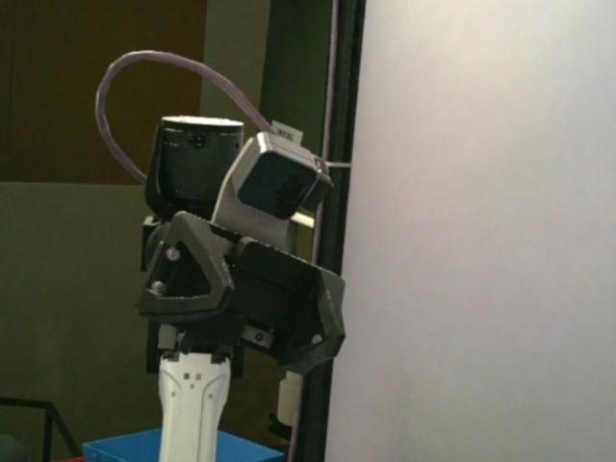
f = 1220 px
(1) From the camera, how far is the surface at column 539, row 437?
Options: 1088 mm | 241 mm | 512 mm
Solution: 1088 mm
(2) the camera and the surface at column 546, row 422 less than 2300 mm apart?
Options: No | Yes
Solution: Yes
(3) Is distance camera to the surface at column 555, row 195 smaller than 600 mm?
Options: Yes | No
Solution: No
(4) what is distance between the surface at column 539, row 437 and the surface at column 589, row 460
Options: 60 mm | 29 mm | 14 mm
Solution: 60 mm
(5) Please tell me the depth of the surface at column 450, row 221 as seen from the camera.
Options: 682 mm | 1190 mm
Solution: 1190 mm
